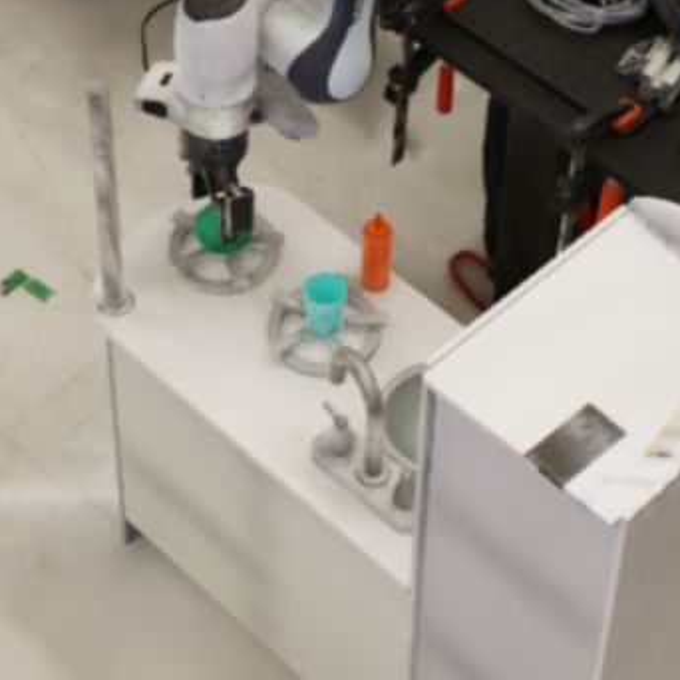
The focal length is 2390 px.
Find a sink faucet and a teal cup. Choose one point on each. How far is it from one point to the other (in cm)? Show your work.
Sink faucet: pixel (372, 390), depth ≈ 251.9 cm
Teal cup: pixel (325, 309), depth ≈ 269.4 cm
Gap in the image plane ≈ 9.9 cm
Depth gap = 269.4 − 251.9 = 17.5 cm
Straight-line distance = √(gap in the image plane² + depth gap²) = √(9.9² + 17.5²) = 20.1 cm
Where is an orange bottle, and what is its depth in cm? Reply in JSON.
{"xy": [368, 275], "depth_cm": 279.1}
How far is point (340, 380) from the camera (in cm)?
259.6
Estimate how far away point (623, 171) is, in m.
2.62
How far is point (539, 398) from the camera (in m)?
2.24
